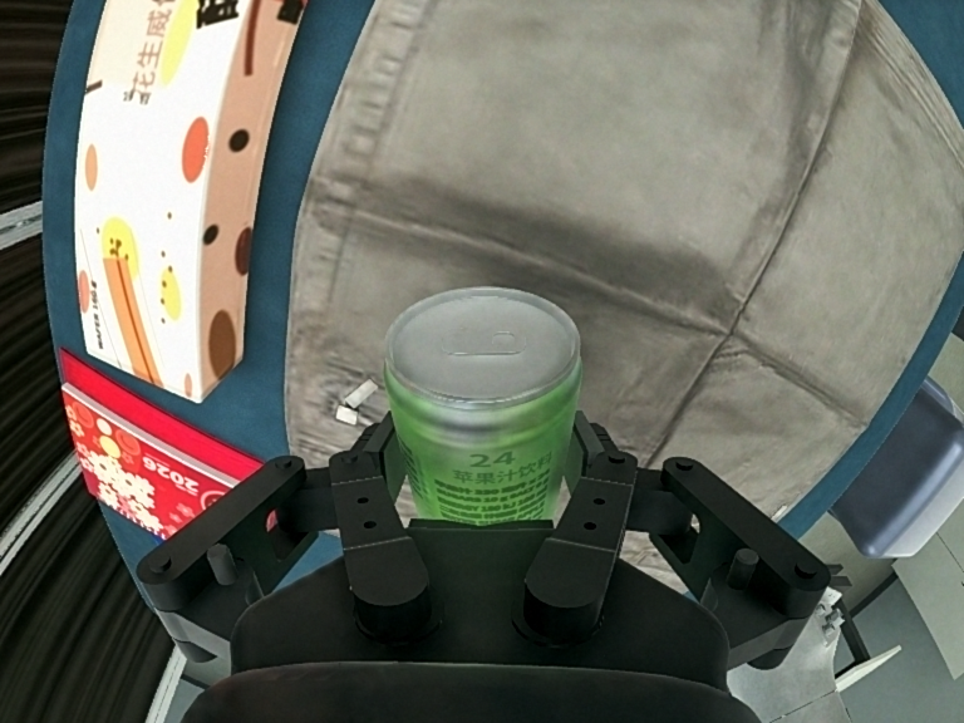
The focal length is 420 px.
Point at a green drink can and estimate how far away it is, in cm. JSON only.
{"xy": [462, 437], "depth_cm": 9.8}
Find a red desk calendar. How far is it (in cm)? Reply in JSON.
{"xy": [113, 441], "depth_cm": 23.8}
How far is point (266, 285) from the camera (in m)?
0.193
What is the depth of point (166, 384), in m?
0.167
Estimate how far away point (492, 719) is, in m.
0.020
